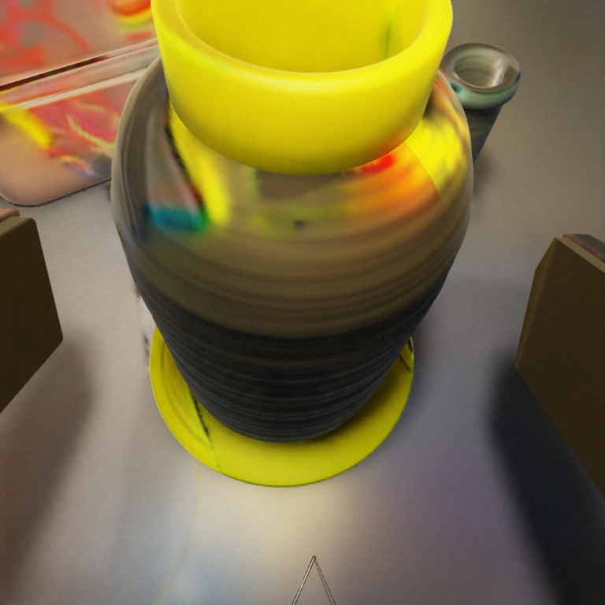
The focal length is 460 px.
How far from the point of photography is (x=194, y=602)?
0.334 feet

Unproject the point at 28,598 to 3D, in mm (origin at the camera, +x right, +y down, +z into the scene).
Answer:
(-61, 66, 101)

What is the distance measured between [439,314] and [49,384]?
0.368 ft

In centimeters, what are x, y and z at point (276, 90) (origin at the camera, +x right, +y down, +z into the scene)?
(-0.2, -1.8, 3.9)

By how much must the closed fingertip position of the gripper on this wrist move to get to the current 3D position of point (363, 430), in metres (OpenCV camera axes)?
(0.018, 0.035, 0.041)

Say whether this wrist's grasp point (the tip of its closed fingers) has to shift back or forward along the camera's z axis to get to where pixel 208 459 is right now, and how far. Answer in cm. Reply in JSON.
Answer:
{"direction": "forward", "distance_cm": 3.7}

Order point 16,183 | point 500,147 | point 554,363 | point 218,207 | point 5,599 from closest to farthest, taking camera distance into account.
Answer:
point 218,207, point 554,363, point 5,599, point 16,183, point 500,147

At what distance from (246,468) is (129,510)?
3.0 cm

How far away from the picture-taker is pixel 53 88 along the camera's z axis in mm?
120

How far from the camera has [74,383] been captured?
124mm

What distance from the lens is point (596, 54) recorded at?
0.199 metres

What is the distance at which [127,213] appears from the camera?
0.180ft

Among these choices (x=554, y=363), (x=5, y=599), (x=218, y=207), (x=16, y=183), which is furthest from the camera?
(x=16, y=183)

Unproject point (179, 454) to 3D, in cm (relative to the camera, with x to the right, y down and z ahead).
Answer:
(-3.1, 3.9, 11.6)

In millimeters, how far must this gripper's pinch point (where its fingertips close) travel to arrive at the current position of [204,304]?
24

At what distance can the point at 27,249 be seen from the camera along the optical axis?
0.225ft

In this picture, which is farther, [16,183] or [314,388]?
[16,183]

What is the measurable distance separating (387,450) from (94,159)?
0.411 feet

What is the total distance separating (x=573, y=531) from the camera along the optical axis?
11.1cm

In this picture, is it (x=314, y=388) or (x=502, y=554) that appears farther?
(x=502, y=554)

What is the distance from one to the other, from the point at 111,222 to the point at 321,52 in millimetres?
107

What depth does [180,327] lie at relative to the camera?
2.48 inches

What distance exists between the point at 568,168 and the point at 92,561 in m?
0.192

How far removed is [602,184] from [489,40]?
0.280 feet

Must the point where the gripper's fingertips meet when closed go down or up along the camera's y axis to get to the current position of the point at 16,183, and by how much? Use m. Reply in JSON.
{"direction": "up", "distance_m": 0.034}

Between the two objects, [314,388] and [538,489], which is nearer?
[314,388]

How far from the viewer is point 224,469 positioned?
113mm
